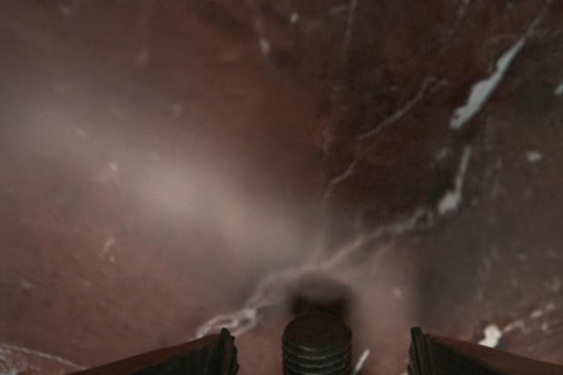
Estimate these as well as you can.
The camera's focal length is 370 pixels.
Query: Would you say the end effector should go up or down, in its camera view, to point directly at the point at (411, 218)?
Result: Up
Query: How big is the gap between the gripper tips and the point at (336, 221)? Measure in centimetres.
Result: Approx. 3.1 centimeters
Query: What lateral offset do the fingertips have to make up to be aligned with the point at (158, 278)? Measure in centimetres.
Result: Left 3.9 centimeters
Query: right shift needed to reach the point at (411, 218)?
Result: Yes
